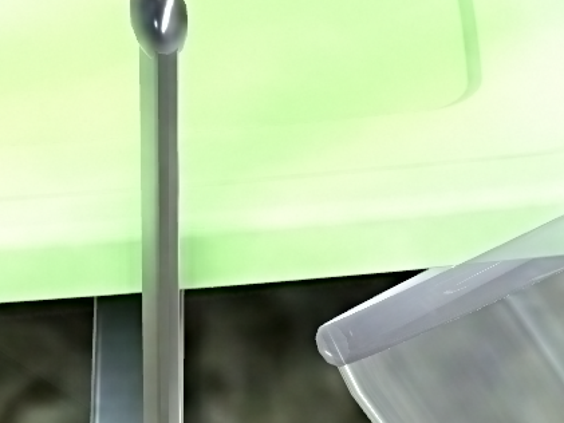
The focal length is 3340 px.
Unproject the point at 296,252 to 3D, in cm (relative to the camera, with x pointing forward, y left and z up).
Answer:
(34.9, -0.2, -0.4)

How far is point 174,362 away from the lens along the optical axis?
1.068 feet

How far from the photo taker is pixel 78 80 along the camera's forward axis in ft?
1.239

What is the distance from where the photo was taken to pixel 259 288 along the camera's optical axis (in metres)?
0.408

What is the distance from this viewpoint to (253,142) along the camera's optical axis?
0.361 metres

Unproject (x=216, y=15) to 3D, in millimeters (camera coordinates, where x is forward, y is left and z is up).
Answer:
(389, 8, 23)

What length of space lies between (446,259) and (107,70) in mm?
51

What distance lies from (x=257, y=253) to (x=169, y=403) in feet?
0.084

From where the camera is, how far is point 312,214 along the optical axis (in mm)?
348

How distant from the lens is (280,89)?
374 mm

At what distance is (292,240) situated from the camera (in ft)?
1.142

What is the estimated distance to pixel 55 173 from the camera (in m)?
0.358

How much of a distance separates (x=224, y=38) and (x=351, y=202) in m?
0.043

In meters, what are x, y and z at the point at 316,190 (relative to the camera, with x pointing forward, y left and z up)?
(0.350, -0.004, 0.002)

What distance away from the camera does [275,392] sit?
0.396 metres
